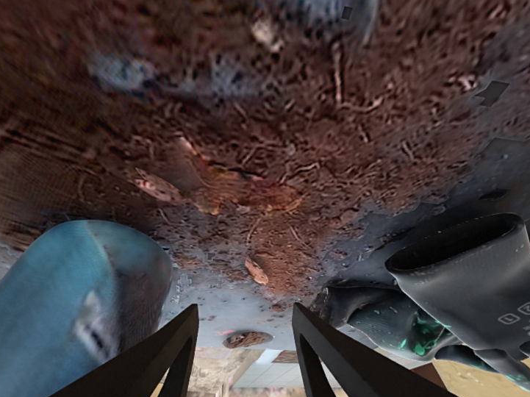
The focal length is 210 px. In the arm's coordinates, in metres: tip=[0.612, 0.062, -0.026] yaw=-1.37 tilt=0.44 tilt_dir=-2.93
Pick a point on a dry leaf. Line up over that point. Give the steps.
Dry leaf: at (253, 270)
Where the gripper would land: (244, 238)
Error right in the image ≈ 0.007 m
Error up in the image ≈ -0.036 m
Image right, in the arm's axes = (cos(yaw), sin(yaw)) = (cos(-1.37), sin(-1.37)) = (0.199, -0.980)
Image up, in the arm's axes = (-sin(yaw), cos(yaw)) = (0.980, 0.199)
Move = error right · image right + error up · image up = 0.007 · (0.199, -0.980) + (-0.036) · (0.980, 0.199) = (-0.034, -0.014) m
Target = tip + move = (0.612, 0.062) + (-0.034, -0.014) = (0.578, 0.048) m
Length of the move = √((-0.034)² + (-0.014)²) = 0.037 m
Lined up before the move (within 0.02 m)? 0.037 ≥ 0.02, so no
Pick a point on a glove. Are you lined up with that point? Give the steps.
Glove: at (470, 279)
Where the gripper would land: (244, 238)
Error right in the image ≈ 0.155 m
Error up in the image ≈ -0.012 m
Image right, in the arm's axes = (cos(yaw), sin(yaw)) = (cos(-1.37), sin(-1.37)) = (0.199, -0.980)
Image up, in the arm's axes = (-sin(yaw), cos(yaw)) = (0.980, 0.199)
Move = error right · image right + error up · image up = 0.155 · (0.199, -0.980) + (-0.012) · (0.980, 0.199) = (0.019, -0.154) m
Target = tip + move = (0.612, 0.062) + (0.019, -0.154) = (0.631, -0.092) m
Length of the move = √(0.019² + (-0.154)²) = 0.155 m
Lined up (within 0.02 m)? 0.155 ≥ 0.02, so no
